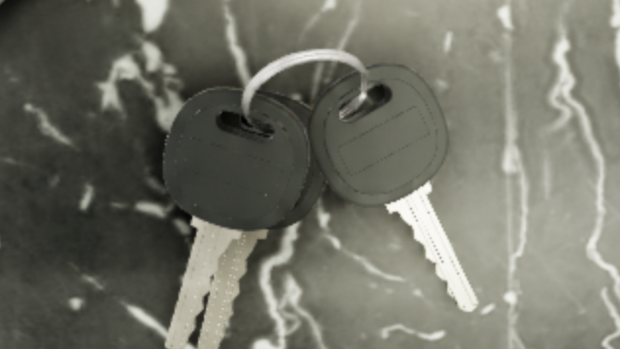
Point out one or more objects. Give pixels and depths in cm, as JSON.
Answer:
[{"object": "black headed keys", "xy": [285, 175], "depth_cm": 14.4}]

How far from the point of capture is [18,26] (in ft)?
0.482

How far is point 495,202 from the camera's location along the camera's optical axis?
16.0 cm

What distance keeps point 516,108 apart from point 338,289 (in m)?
0.053

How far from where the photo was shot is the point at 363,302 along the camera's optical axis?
0.162 m

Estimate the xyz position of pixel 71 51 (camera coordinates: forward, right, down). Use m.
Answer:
(0.148, -0.046, -0.024)

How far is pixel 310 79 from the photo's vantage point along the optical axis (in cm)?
15.2

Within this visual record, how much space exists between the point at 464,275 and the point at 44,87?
0.302 ft

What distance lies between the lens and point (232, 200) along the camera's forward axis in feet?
0.481

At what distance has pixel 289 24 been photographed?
150 millimetres

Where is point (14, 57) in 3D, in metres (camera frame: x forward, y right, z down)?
(0.148, -0.056, -0.022)

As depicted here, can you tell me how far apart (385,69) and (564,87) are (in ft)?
0.127

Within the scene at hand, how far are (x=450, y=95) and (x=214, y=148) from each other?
4.9 cm

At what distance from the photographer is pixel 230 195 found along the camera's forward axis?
0.146m

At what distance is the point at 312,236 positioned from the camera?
15.8 cm
